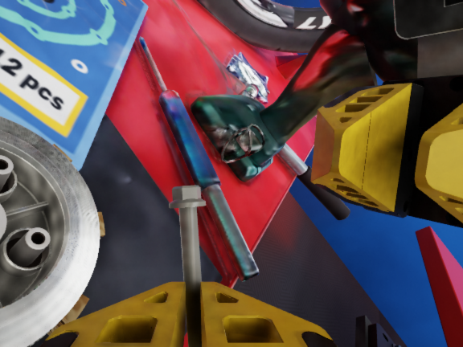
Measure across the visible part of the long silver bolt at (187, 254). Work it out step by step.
Physical size: about 4.6 cm
Edge pixels: (187, 185), (187, 338)
Size in the image = 338 - 185 = 153 px
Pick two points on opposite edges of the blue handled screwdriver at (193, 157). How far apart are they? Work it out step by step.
Physical size: about 2.2 cm
Edge pixels: (184, 162), (206, 152)
Size in the image = sqrt((206 - 184)^2 + (162 - 152)^2) = 24 px
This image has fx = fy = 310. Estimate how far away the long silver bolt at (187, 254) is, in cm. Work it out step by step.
Depth = focal length * physical size / size in the image = 310 * 4.6 / 153 = 9.3 cm
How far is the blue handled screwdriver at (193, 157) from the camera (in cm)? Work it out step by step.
Depth = focal length * physical size / size in the image = 310 * 2.2 / 24 = 28.4 cm
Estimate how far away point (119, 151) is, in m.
0.240
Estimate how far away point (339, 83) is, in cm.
29.3
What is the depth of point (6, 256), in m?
0.129
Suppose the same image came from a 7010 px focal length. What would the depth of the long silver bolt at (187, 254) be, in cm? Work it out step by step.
Depth = focal length * physical size / size in the image = 7010 * 4.6 / 153 = 210.8 cm
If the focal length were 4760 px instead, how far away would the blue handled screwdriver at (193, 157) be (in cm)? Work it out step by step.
Depth = focal length * physical size / size in the image = 4760 * 2.2 / 24 = 436.3 cm
